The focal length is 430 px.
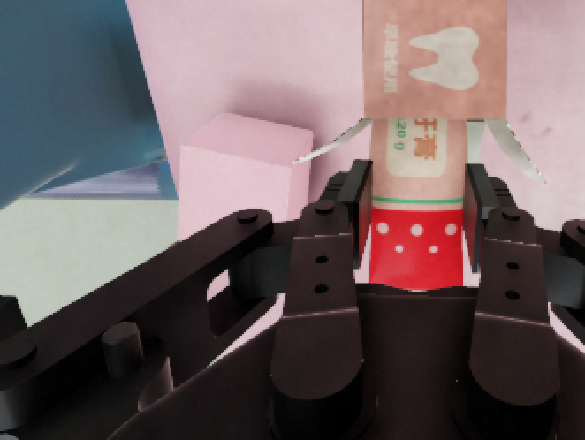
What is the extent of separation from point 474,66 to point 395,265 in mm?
75

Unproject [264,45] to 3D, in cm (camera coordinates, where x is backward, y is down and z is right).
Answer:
(-30.2, -12.5, -1.5)

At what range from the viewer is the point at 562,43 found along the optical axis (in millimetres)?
238

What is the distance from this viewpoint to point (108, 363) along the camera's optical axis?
89 millimetres

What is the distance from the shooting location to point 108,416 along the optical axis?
0.273 feet

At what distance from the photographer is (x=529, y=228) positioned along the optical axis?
97 mm

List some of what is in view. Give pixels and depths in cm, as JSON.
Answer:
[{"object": "toothpaste box", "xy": [432, 15], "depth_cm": 11.8}]

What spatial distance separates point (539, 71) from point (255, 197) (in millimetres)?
213

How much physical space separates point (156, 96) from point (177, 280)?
280mm

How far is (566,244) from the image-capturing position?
9.4 centimetres

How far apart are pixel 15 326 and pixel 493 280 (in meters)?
0.511

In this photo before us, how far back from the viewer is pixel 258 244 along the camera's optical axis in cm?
11.4

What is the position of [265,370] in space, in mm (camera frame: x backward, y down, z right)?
(-76, 21, -1)

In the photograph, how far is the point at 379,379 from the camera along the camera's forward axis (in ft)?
0.230

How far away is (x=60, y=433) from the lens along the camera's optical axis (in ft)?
0.270
